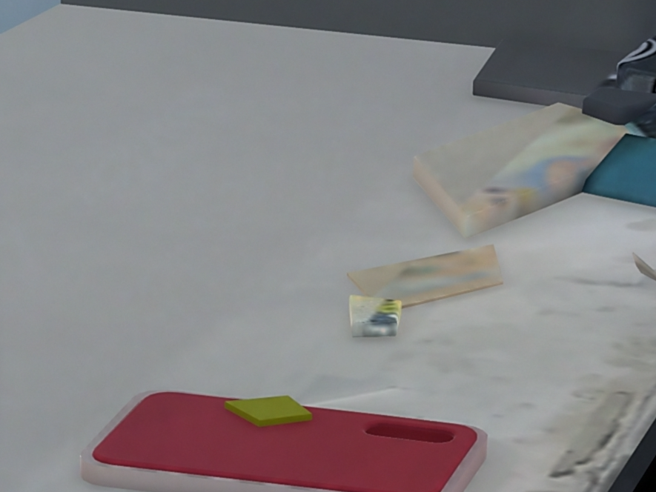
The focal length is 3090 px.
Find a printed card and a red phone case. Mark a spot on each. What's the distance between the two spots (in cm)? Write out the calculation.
Printed card: pixel (418, 277), depth ≈ 140.7 cm
Red phone case: pixel (207, 439), depth ≈ 117.9 cm
Gap in the image plane ≈ 10.7 cm
Depth gap = 140.7 − 117.9 = 22.8 cm
Total distance = √(gap in the image plane² + depth gap²) = √(10.7² + 22.8²) = 25.2 cm
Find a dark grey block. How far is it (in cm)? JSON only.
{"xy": [605, 106], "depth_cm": 163.7}
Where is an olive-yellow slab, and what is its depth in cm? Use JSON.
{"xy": [243, 408], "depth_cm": 120.4}
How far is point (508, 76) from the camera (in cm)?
173.8
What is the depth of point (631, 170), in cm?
154.1
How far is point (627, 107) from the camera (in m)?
1.63
